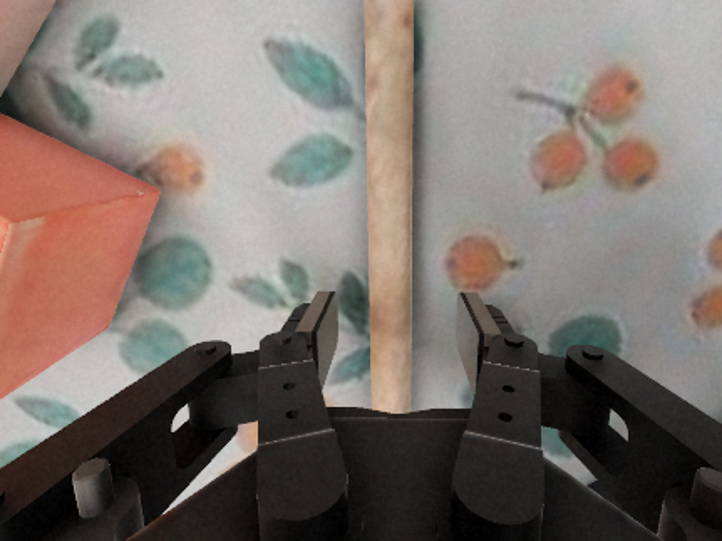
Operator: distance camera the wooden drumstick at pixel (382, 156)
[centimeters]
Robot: 14.2 centimetres
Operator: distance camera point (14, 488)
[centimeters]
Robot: 7.1 centimetres
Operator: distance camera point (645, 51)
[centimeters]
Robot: 13.8 centimetres
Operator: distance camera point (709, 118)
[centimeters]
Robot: 14.3 centimetres
